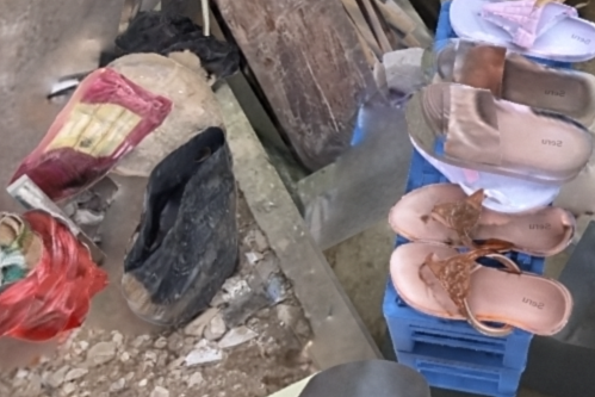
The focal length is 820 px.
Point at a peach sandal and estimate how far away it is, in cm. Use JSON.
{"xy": [414, 278], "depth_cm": 87.4}
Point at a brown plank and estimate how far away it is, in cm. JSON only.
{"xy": [279, 60], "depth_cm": 139.0}
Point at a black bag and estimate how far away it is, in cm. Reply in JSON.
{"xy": [160, 281], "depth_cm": 118.7}
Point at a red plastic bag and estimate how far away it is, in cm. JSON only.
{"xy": [25, 295], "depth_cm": 114.5}
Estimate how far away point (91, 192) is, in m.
1.345
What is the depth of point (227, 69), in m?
1.320
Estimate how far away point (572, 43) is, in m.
0.936
